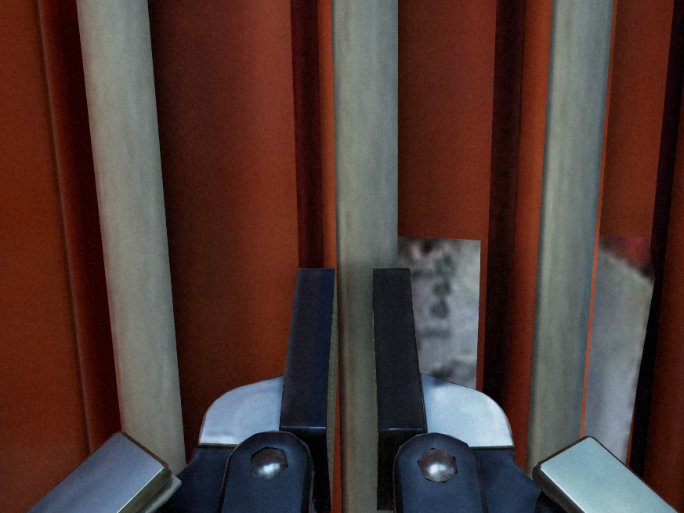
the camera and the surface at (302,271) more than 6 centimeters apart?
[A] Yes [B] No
A
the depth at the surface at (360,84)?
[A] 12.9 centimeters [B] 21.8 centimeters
A
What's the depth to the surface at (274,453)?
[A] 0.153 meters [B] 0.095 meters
B
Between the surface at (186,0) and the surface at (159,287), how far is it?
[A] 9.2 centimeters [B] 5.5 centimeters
B
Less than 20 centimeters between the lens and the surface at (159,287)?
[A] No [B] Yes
B
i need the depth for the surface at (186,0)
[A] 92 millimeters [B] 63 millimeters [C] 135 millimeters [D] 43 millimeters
C
